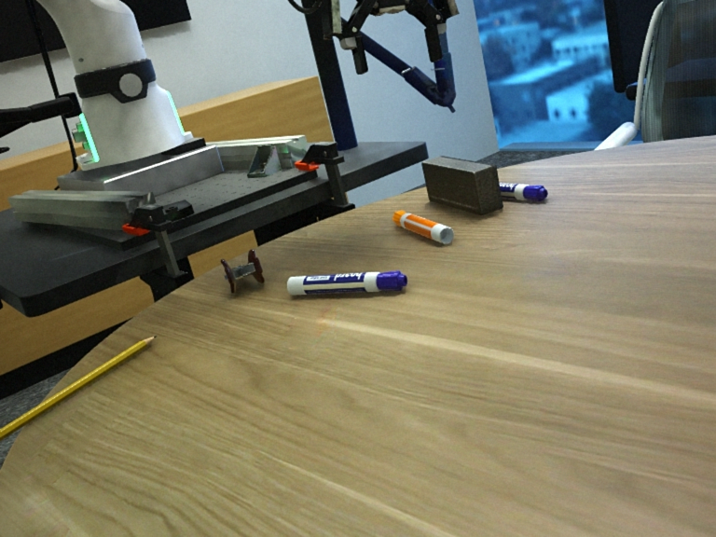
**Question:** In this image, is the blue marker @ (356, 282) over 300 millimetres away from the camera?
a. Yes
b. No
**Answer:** a.

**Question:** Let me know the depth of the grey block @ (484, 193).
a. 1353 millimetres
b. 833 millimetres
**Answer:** b.

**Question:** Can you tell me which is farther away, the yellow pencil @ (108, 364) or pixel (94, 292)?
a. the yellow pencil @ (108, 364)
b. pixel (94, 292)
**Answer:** b.

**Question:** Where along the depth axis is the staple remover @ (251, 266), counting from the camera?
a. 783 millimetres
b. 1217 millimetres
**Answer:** a.

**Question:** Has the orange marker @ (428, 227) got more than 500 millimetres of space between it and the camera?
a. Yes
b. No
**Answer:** a.

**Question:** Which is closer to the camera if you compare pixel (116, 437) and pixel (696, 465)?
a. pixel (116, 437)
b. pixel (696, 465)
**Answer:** b.

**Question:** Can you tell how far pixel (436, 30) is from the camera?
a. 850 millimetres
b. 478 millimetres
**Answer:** a.

